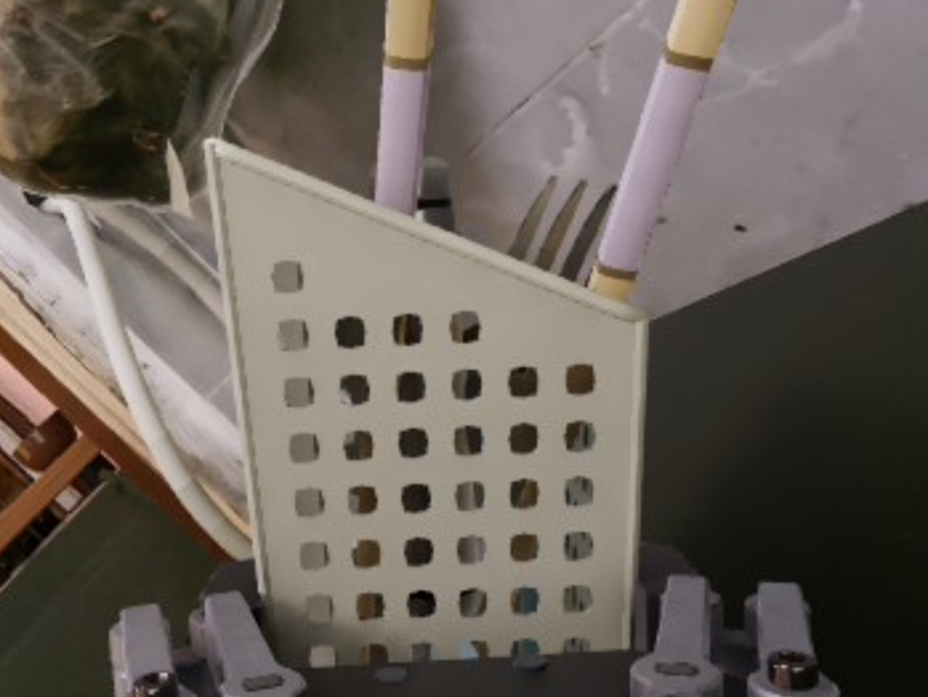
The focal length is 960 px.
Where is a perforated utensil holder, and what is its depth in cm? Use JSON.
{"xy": [354, 254], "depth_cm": 16.6}
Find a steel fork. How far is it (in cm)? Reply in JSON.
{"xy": [580, 243], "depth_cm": 18.0}
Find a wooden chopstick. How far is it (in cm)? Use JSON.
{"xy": [660, 152], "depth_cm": 14.9}
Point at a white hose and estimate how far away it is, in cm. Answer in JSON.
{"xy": [110, 315], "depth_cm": 68.8}
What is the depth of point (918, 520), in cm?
25.3
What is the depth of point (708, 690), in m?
0.116
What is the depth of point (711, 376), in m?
0.424
